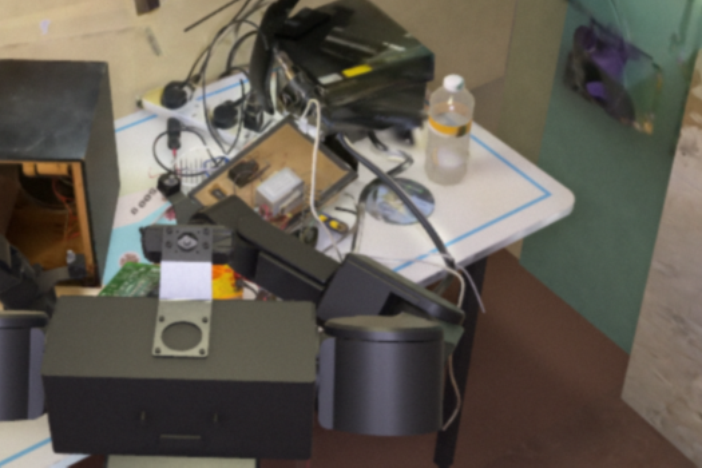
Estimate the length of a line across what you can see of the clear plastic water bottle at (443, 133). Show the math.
Actual span ≈ 7.2 cm
Edges: (428, 132), (470, 136)
Span in the image = √((470 − 428)² + (136 − 132)²) = 42 px
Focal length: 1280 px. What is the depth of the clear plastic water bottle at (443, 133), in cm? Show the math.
Distance from the camera = focal length × actual span ÷ span in the image = 1280 × 7.2 ÷ 42 = 219.4 cm
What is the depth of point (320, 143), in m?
2.223
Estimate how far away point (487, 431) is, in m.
2.856
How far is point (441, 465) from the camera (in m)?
2.762
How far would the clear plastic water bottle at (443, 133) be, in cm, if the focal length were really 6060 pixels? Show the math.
Distance from the camera = focal length × actual span ÷ span in the image = 6060 × 7.2 ÷ 42 = 1038.9 cm
